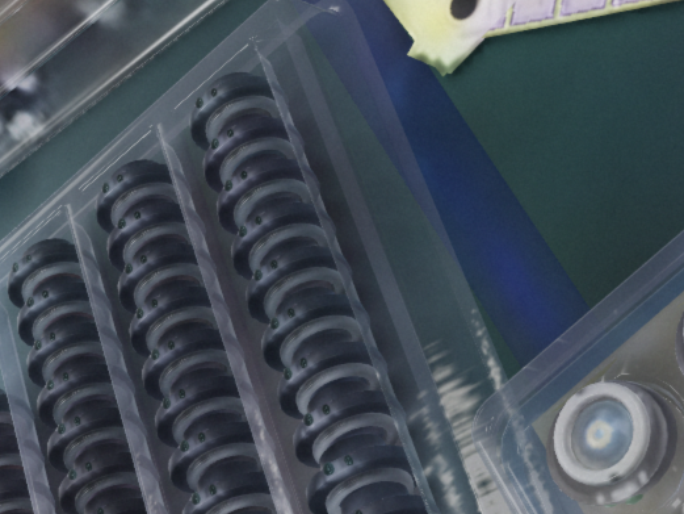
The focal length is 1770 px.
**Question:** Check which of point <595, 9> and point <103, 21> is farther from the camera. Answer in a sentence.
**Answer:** Point <103, 21>, it's more distant.

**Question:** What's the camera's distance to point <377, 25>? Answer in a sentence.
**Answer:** I'd say 681 mm.

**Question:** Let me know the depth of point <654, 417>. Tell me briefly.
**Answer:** Maybe 506 mm.

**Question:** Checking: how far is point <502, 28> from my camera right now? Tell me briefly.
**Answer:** 638 mm.

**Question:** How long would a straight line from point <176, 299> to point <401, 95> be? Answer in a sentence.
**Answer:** That's roughly 111 mm.

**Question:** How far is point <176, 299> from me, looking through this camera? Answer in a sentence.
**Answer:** It's about 651 mm away.

